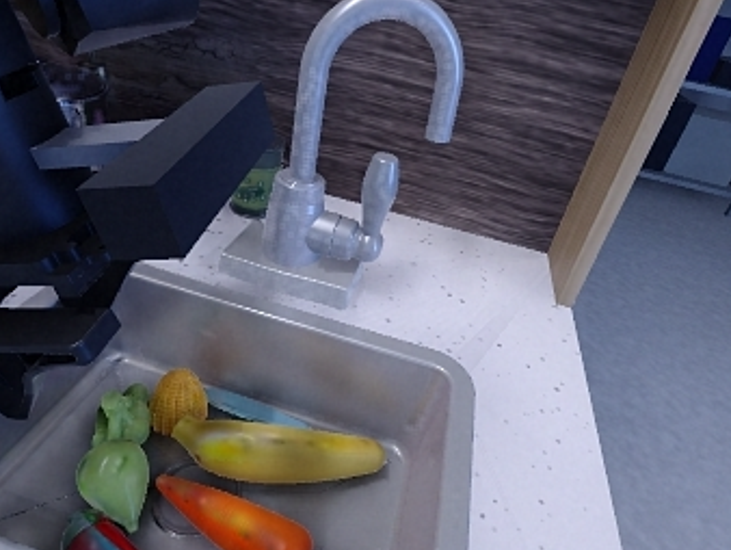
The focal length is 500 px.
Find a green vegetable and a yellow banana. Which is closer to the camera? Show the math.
Green vegetable: pixel (120, 477), depth: about 25.6 cm
Yellow banana: pixel (319, 457), depth: about 28.5 cm
Depths: 25.6 < 28.5
Closer: green vegetable
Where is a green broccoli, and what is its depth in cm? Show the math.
Location: (130, 403)
Edges: (97, 416), (150, 413)
Size in pixels = sqrt((150 - 97)^2 + (416 - 413)^2) = 53 px
True size: about 3.0 cm
Distance from the camera = focal length * true size / size in pixels = 500 * 3.0 / 53 = 28.3 cm
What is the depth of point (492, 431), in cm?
26.9
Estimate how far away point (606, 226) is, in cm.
34.7
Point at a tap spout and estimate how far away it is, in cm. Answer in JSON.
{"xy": [446, 105], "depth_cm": 31.7}
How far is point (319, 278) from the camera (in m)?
0.334
